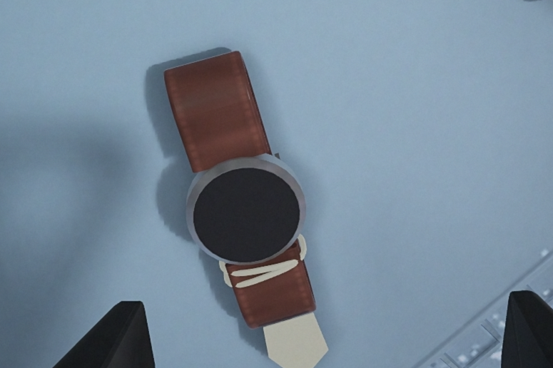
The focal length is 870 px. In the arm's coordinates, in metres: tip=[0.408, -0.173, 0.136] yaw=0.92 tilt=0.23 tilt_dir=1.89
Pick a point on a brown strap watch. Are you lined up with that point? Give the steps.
Brown strap watch: pixel (267, 211)
Where the gripper would land: (269, 75)
Gap right in the image ≈ -0.003 m
Gap up in the image ≈ -0.027 m
Image right, in the arm's axes = (cos(yaw), sin(yaw)) = (cos(0.92), sin(0.92)) = (0.606, 0.796)
Image up, in the arm's axes = (-sin(yaw), cos(yaw)) = (-0.796, 0.606)
Move = gap right * image right + gap up * image up = -0.003 * (0.606, 0.796) + (-0.027) * (-0.796, 0.606) = (0.020, -0.019) m
Goal = tip + move = (0.408, -0.173) + (0.020, -0.019) = (0.428, -0.192) m
Length of the move = sqrt(0.020^2 + (-0.019)^2) = 0.028 m
Lined up (within 0.02 m)? 0.028 >= 0.02, so no
